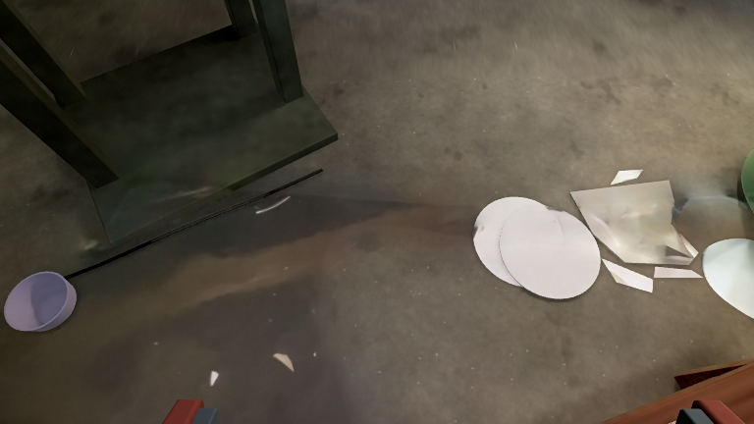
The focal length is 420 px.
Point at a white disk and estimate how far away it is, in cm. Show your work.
Pixel: (552, 249)
Edge pixels: (512, 215), (586, 289)
Span in pixels = √((586 − 512)² + (289 − 215)²) = 105 px
Actual span ≈ 20.2 cm
Depth = focal length × actual span / span in pixels = 420 × 20.2 / 105 = 80.8 cm
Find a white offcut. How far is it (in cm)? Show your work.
Pixel: (662, 272)
Edge pixels: (655, 272), (694, 272)
Span in pixels = 694 − 655 = 39 px
Actual span ≈ 8.1 cm
Depth = focal length × actual span / span in pixels = 420 × 8.1 / 39 = 87.2 cm
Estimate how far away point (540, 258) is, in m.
0.852
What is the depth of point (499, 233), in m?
0.881
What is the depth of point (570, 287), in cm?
82.6
